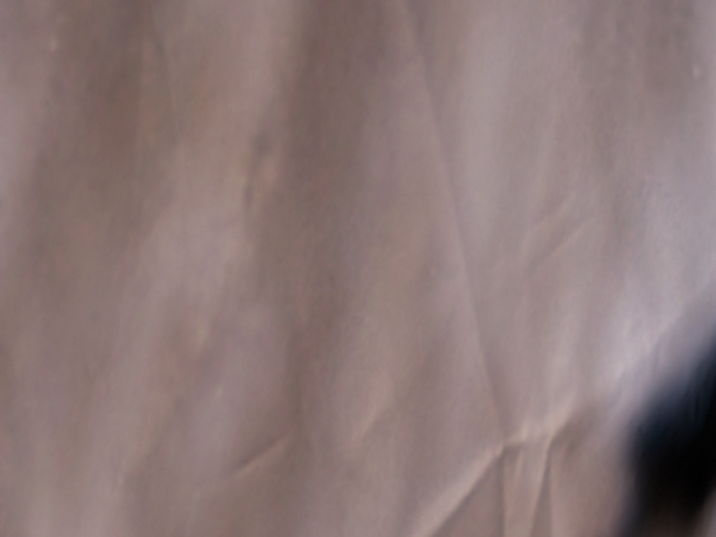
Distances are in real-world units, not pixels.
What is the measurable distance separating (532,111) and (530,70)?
17 millimetres

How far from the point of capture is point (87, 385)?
817 millimetres

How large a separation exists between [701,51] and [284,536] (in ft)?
1.086

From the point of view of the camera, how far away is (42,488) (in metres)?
0.799

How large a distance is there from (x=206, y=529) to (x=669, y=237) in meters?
0.317

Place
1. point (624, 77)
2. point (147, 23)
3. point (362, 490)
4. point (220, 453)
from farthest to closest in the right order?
point (624, 77)
point (362, 490)
point (220, 453)
point (147, 23)

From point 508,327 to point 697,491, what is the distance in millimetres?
187

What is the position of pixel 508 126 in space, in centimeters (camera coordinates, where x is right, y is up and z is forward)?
(6.0, 5.7, 101.3)

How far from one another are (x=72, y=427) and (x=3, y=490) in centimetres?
4.1

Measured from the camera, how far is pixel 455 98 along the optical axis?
3.203 feet

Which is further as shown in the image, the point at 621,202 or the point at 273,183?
the point at 621,202

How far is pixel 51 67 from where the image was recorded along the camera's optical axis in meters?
0.782

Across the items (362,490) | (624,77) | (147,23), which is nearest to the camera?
(147,23)

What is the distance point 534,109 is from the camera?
3.373 ft

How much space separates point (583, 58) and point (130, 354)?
11.77 inches

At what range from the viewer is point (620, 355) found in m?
1.100

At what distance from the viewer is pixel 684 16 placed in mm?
1111

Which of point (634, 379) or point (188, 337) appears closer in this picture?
point (188, 337)

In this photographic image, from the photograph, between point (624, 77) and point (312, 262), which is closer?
point (312, 262)

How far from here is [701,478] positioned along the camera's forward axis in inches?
46.11

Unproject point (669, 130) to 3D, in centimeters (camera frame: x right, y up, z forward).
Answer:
(13.7, 6.1, 111.1)

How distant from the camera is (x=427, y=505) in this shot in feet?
3.283

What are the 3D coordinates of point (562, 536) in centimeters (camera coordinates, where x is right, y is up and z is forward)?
(8.8, -11.5, 108.1)
